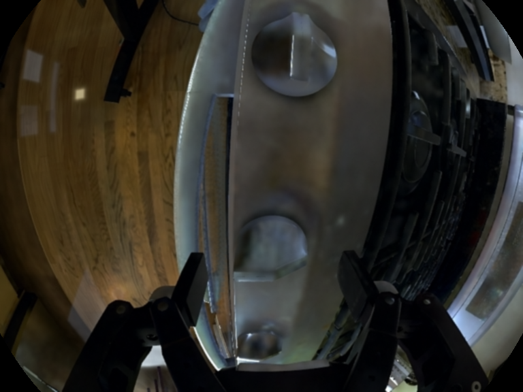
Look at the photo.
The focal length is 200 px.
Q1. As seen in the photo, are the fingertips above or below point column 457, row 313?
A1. above

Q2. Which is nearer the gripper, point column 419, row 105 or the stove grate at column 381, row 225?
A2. stove grate at column 381, row 225

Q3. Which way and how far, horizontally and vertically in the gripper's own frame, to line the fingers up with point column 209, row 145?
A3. 9.2 cm left, then 4.4 cm up

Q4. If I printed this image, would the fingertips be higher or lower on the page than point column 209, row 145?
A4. lower

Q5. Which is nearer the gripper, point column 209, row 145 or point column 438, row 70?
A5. point column 209, row 145

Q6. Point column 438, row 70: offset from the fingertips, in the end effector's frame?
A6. 25.6 cm right, then 19.0 cm up, then 13.1 cm forward

